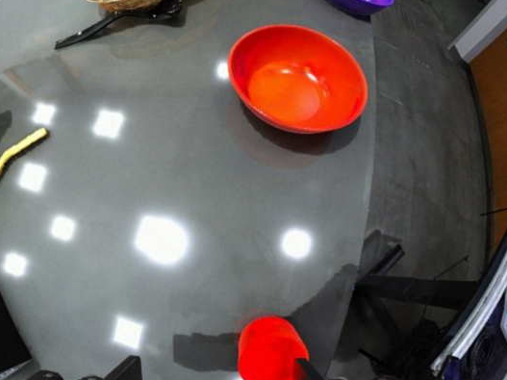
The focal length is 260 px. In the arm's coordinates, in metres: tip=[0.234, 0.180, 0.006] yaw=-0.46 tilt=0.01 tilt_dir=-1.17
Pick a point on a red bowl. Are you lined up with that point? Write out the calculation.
Red bowl: at (286, 78)
Going straight down, the gripper lands at: (218, 331)
Error right in the picture ~ 0.074 m
Error up in the picture ~ 0.265 m
Picture right, in the arm's axes = (cos(yaw), sin(yaw)) = (cos(-0.46), sin(-0.46)) = (0.896, -0.444)
Picture up, in the arm's axes = (-sin(yaw), cos(yaw)) = (0.444, 0.896)
Move = error right * picture right + error up * picture up = 0.074 * (0.896, -0.444) + 0.265 * (0.444, 0.896) = (0.184, 0.205) m
Target = tip + move = (0.234, 0.180) + (0.184, 0.205) = (0.418, 0.385) m
Length of the move = sqrt(0.184**2 + 0.205**2) = 0.275 m
Lined up (within 0.02 m)? 0.275 >= 0.02, so no
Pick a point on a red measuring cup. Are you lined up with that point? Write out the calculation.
Red measuring cup: at (275, 361)
Going straight down, the gripper lands at: (218, 331)
Error right in the picture ~ 0.052 m
Error up in the picture ~ -0.031 m
Picture right, in the arm's axes = (cos(yaw), sin(yaw)) = (cos(-0.46), sin(-0.46)) = (0.896, -0.444)
Picture up, in the arm's axes = (-sin(yaw), cos(yaw)) = (0.444, 0.896)
Move = error right * picture right + error up * picture up = 0.052 * (0.896, -0.444) + (-0.031) * (0.444, 0.896) = (0.033, -0.051) m
Target = tip + move = (0.234, 0.180) + (0.033, -0.051) = (0.267, 0.129) m
Length of the move = sqrt(0.033**2 + (-0.051)**2) = 0.061 m
Lined up (within 0.02 m)? 0.061 >= 0.02, so no
